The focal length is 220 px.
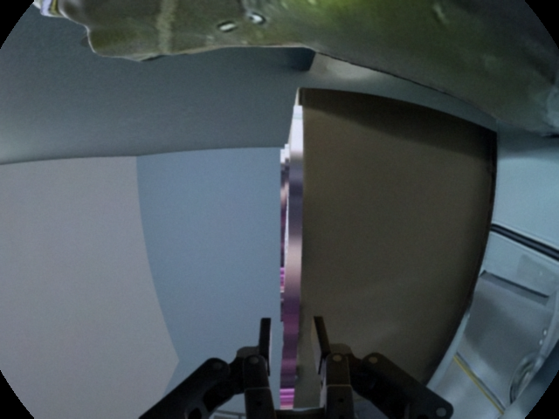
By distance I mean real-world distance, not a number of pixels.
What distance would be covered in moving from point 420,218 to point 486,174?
80 millimetres

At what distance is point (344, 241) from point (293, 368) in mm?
95

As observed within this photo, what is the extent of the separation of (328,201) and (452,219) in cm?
10.2

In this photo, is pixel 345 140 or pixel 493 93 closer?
pixel 493 93

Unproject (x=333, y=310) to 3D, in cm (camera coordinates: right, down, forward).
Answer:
(4.0, 7.4, 14.9)

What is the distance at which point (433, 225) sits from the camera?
134mm

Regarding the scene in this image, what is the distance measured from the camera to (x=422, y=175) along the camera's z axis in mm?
127

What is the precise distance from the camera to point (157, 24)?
0.046 meters

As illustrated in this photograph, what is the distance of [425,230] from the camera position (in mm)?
134

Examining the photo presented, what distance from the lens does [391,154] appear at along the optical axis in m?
0.124

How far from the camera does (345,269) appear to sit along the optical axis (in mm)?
141

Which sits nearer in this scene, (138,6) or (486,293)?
(138,6)

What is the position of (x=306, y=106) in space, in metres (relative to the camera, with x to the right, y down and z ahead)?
(0.016, -0.061, 0.121)

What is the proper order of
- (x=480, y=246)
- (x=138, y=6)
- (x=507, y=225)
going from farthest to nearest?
(x=480, y=246)
(x=507, y=225)
(x=138, y=6)

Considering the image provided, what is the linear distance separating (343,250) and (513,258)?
0.427 ft

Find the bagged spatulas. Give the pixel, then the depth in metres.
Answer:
(296,228), 0.105 metres

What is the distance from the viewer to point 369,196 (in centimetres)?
13.0

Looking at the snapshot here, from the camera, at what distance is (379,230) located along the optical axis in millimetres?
135
